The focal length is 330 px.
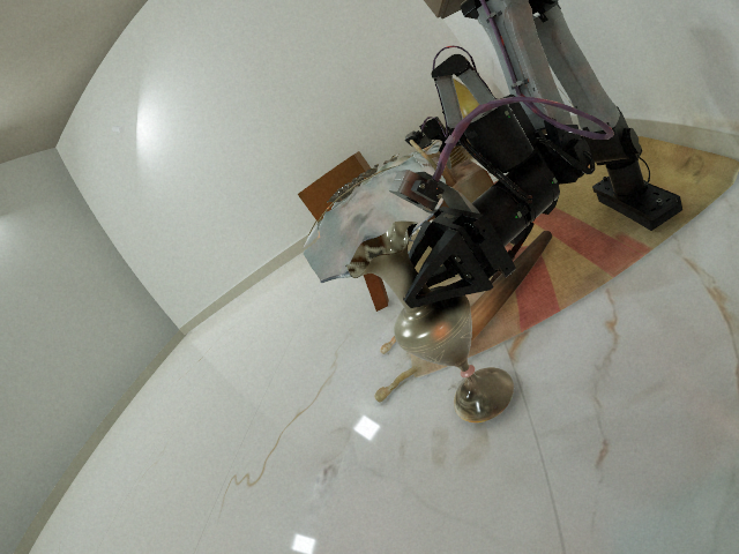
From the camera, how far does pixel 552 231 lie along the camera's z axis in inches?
23.84

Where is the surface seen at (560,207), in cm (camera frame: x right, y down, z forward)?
(43.6, -15.9, 65.8)

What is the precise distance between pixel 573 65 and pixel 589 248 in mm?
306

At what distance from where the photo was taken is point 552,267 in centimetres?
52.0

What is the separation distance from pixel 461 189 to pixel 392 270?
0.44 metres

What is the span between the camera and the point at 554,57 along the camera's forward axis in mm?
343

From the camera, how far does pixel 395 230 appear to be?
1.076 feet

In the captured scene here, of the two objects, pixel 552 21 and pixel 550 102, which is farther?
pixel 552 21

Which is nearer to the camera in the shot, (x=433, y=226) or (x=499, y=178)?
(x=499, y=178)

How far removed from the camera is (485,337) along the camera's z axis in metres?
0.49

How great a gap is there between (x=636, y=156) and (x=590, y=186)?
279mm

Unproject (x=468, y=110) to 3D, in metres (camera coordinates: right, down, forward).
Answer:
(0.507, -0.857, 1.504)

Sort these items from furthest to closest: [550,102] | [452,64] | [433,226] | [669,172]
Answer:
[452,64], [669,172], [433,226], [550,102]

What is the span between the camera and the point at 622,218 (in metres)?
0.48

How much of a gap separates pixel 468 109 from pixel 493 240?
1.53 meters

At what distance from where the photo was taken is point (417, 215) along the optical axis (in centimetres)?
66.7

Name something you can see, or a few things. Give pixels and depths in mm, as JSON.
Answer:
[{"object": "shiny metal vase", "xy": [435, 334], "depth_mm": 302}]

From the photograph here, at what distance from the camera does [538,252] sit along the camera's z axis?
55.5 cm
